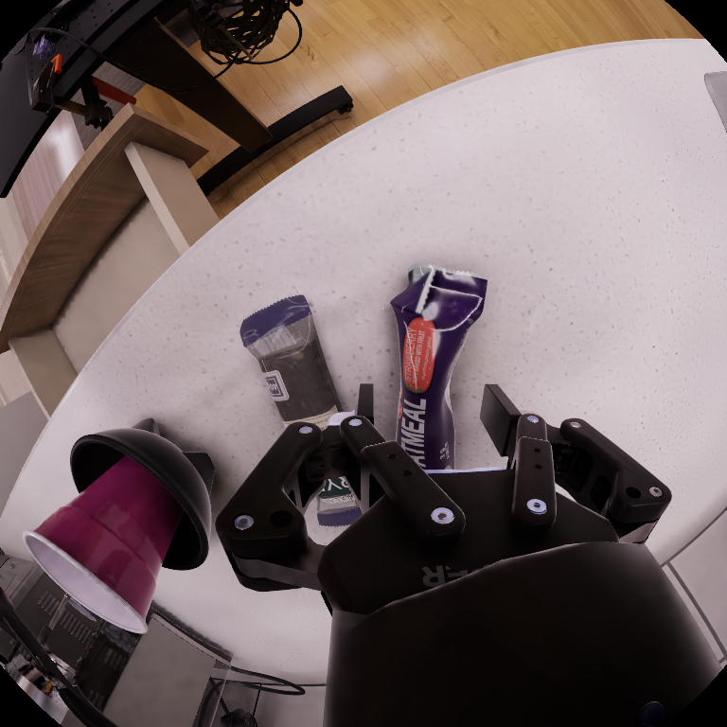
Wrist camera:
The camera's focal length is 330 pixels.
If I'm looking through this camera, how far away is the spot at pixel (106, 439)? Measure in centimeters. Estimated at 14.8 cm.
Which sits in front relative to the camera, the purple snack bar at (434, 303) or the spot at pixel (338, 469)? Looks like the spot at pixel (338, 469).
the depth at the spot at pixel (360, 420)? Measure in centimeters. Roughly 12.1 cm.
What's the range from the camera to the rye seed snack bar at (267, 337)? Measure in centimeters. Maybe 17.7 cm.
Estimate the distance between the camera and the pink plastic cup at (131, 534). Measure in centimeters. Around 13.1 cm.
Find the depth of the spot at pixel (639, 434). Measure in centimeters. Looks like 20.1 cm.
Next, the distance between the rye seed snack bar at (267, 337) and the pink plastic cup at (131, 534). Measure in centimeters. About 14.1 cm apart.
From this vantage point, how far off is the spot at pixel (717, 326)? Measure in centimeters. 16.6 cm from the camera.
